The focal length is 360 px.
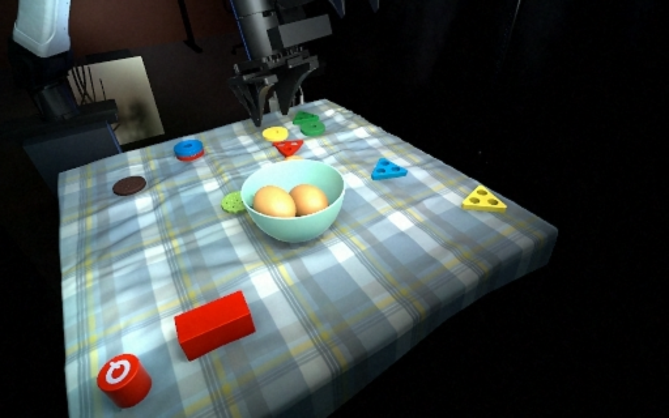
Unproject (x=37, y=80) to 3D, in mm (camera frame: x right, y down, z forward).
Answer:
(-526, -228, 632)

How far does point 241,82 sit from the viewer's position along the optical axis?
1.737 feet

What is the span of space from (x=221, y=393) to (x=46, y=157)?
649mm

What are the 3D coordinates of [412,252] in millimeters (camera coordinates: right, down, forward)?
(86, 48, 396)

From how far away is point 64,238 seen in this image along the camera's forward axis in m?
0.44

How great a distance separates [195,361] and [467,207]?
0.34 m

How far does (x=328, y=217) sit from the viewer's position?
1.252ft

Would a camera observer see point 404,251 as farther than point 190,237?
No

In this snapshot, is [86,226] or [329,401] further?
[86,226]

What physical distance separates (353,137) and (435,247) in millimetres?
284

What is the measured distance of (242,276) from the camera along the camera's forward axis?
0.37 meters

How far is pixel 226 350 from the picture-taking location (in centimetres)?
30.7

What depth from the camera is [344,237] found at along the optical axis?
419mm

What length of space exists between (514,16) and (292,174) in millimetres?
483

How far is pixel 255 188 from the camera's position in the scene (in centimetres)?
43.2

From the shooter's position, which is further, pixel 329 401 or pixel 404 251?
pixel 404 251

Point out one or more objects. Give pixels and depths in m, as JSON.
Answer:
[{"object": "red cylinder", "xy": [120, 371], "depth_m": 0.268}, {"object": "pale green bowl", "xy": [310, 175], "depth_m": 0.457}, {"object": "red block", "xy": [226, 327], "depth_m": 0.301}, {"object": "blue disc", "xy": [184, 150], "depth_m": 0.569}, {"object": "yellow triangle", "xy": [484, 196], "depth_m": 0.457}]

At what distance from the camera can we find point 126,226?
0.45m
